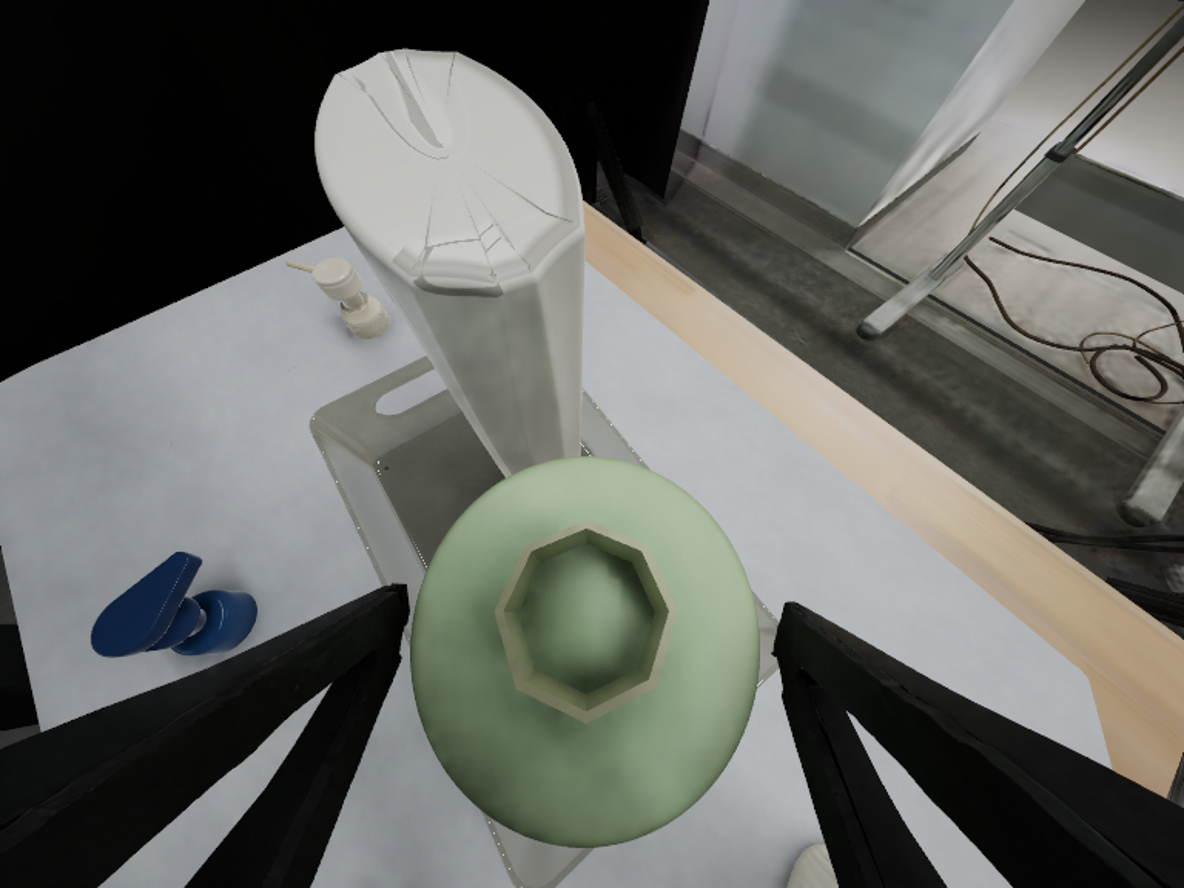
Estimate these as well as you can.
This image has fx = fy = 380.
the green bottle near (532,595) width (real) = 74 mm
the white container near (506,327) real width = 50 mm
the green bottle near (532,595) observed depth = 78 mm
